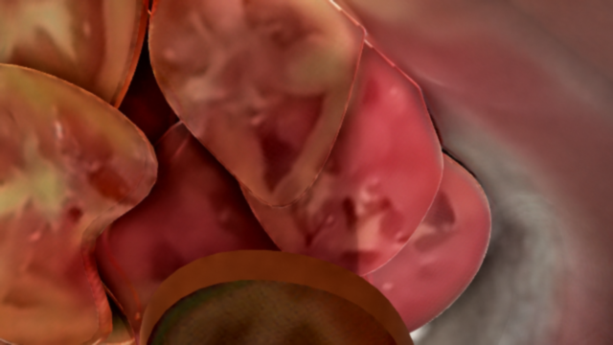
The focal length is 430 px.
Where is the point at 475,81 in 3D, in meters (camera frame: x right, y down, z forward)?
(0.040, -0.021, 0.101)

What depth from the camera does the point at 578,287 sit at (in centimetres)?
13.5

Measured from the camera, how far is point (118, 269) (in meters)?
0.115

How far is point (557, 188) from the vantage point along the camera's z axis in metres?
0.122

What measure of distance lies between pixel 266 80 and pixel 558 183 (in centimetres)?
8.6

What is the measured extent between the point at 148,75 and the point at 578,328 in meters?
0.154

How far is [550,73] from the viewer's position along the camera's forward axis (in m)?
0.078

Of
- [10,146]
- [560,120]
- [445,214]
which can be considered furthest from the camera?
[445,214]

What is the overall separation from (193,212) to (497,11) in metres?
0.088

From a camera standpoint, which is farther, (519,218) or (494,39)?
(519,218)

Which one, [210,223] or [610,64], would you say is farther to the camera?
[210,223]

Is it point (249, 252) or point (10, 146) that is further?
point (10, 146)

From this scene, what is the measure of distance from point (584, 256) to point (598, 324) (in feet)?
0.069

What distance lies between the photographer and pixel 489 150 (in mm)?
136

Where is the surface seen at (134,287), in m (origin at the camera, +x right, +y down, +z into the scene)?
(-0.047, 0.032, 0.117)

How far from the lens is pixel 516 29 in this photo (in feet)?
0.242

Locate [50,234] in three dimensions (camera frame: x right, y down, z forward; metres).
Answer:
(-0.067, 0.016, 0.111)

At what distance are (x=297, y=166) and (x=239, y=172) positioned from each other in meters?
0.016

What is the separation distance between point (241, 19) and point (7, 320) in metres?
0.096

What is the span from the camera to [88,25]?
10.3 cm

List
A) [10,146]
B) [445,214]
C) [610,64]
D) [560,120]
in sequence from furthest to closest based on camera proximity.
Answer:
[445,214]
[10,146]
[560,120]
[610,64]

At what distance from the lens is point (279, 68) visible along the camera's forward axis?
0.112 meters

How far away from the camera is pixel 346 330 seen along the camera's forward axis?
8.5 cm
